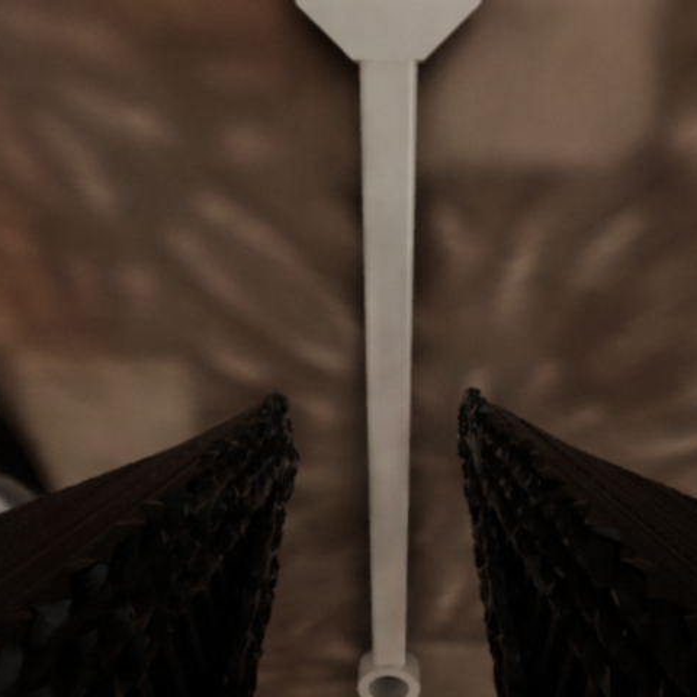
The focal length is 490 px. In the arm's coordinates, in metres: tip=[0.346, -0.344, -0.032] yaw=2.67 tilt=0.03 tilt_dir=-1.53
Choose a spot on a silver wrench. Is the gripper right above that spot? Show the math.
Silver wrench: at (397, 53)
Spot straight below the gripper: (380, 395)
Offset right in the picture ≈ 0.004 m
Offset up in the picture ≈ 0.066 m
Picture right, in the arm's axes = (cos(yaw), sin(yaw)) = (cos(2.67), sin(2.67)) = (-0.891, 0.454)
Picture up, in the arm's axes = (-sin(yaw), cos(yaw)) = (-0.454, -0.891)
Move = offset right · picture right + offset up · picture up = 0.004 · (-0.891, 0.454) + 0.066 · (-0.454, -0.891) = (-0.034, -0.057) m
Target = tip + move = (0.346, -0.344) + (-0.034, -0.057) = (0.312, -0.401) m
Distance to move = √((-0.034)² + (-0.057)²) = 0.066 m
Lined up (within 0.02 m)? 0.066 ≥ 0.02, so no
